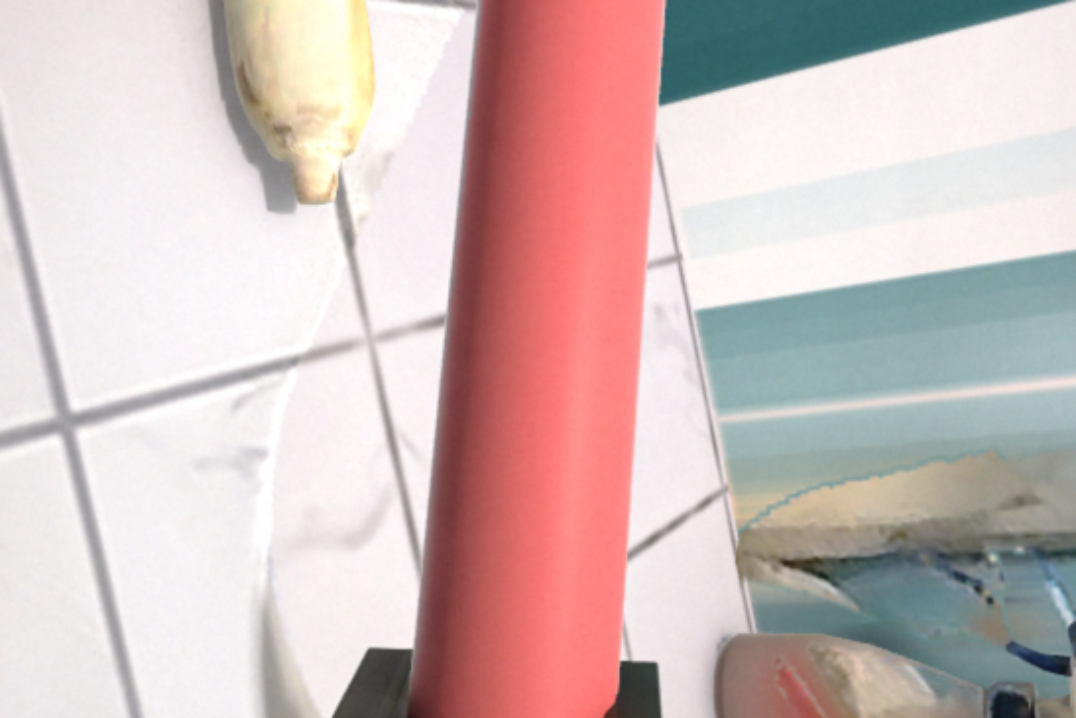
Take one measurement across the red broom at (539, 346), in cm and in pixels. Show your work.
Actual size ~ 2.4 cm
Endpoints: (444, 337), (640, 356)
Size in pixels = sqrt((640 - 444)**2 + (356 - 337)**2) = 197 px
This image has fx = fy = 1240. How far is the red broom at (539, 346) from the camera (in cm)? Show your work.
Distance = focal length * actual size / size in pixels = 1240 * 2.4 / 197 = 15.1 cm
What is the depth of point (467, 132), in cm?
15.4
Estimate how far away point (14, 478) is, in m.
0.372
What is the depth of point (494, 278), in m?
0.145
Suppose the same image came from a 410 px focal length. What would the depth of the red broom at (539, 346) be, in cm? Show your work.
Distance = focal length * actual size / size in pixels = 410 * 2.4 / 197 = 5.0 cm
